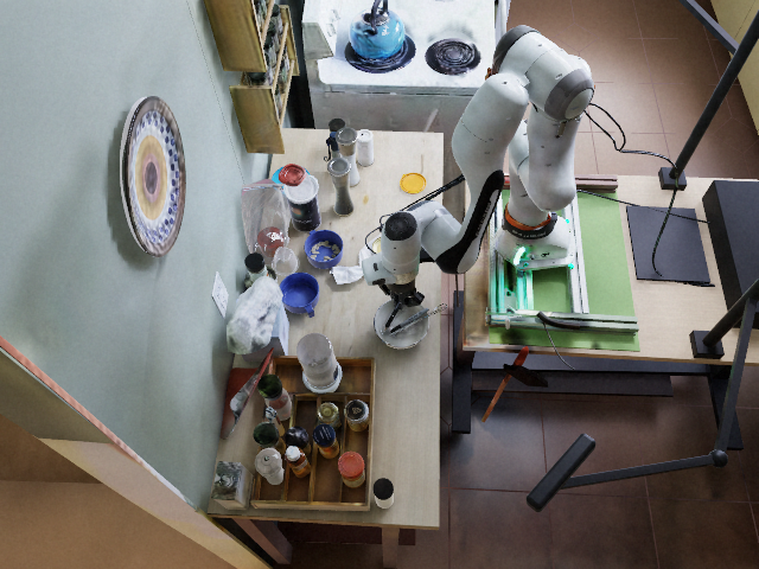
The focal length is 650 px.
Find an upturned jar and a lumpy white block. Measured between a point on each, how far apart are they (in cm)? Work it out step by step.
Upturned jar: at (319, 351), depth ≈ 143.7 cm
Lumpy white block: at (250, 331), depth ≈ 150.2 cm
Offset across the image ≈ 17.0 cm
Depth offset = 150.2 - 143.7 = 6.5 cm
Distance = sqrt(offset across the image^2 + depth offset^2) = sqrt(17.0^2 + 6.5^2) = 18.2 cm
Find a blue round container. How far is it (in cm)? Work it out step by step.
Position in the image: (306, 296)
Edges: (298, 272), (298, 314)
Apparent size = 314 - 272 = 42 px
True size ≈ 11.8 cm
Depth = focal length * true size / apparent size = 650 * 11.8 / 42 = 182.6 cm
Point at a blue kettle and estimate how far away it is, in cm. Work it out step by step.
Position in the image: (389, 43)
Edges: (354, 49), (399, 16)
Apparent size = sqrt((399 - 354)^2 + (49 - 16)^2) = 56 px
True size ≈ 18.8 cm
Depth = focal length * true size / apparent size = 650 * 18.8 / 56 = 218.2 cm
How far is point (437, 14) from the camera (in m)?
2.364
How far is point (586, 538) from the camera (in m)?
2.269
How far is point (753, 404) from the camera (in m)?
2.503
